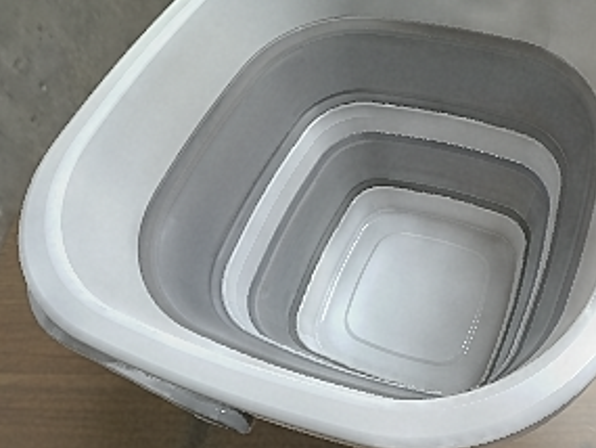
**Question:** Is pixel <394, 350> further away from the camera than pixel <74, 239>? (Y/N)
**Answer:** Y

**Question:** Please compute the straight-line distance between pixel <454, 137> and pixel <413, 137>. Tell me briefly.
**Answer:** Looks like 33 mm.

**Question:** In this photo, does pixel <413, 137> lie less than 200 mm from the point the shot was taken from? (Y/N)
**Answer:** N

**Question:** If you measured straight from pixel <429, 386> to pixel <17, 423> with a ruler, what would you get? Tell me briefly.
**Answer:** About 303 mm, straight-line.

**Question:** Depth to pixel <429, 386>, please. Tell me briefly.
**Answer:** Looks like 316 mm.

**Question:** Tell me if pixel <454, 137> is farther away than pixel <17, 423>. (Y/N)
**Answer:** N

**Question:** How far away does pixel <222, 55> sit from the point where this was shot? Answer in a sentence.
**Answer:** The depth is 282 mm.

